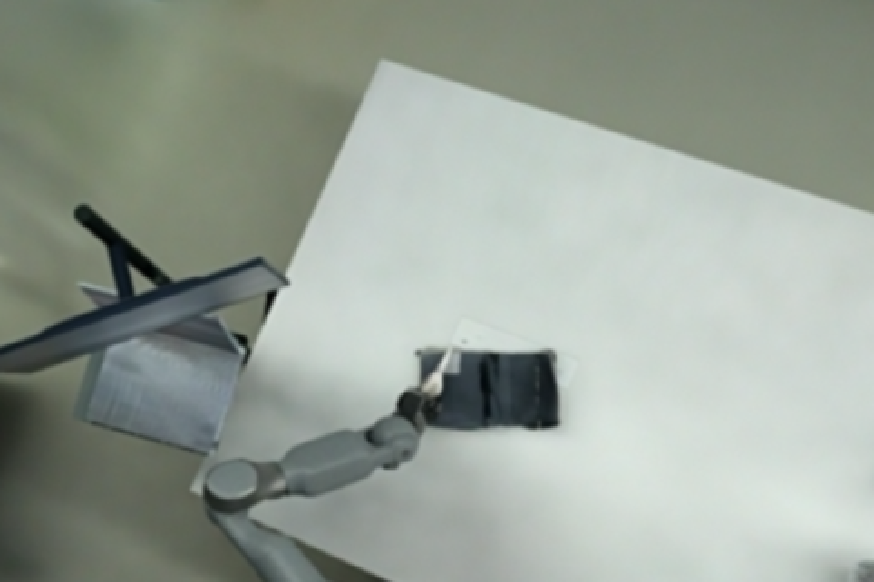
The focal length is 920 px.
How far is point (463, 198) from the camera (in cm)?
222.9
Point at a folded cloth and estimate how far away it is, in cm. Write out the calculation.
Location: (499, 388)
Endpoints: (494, 351), (494, 427)
Apparent span = 427 − 351 = 76 px
Physical span ≈ 17.9 cm
Distance = focal length × physical span / apparent span = 920 × 17.9 / 76 = 216.7 cm
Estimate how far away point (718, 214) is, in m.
2.112
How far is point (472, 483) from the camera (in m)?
2.117
